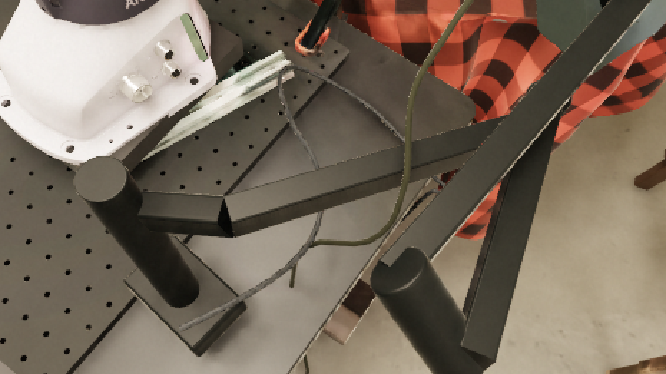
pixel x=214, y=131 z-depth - 63.5 cm
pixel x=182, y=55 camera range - 57.9 cm
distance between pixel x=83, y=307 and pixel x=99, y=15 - 25.7 cm
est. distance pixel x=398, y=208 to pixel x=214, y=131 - 29.4 cm
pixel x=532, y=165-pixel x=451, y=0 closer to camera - Pixel x=532, y=165
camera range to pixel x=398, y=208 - 40.5 cm
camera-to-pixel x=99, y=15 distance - 49.2 cm
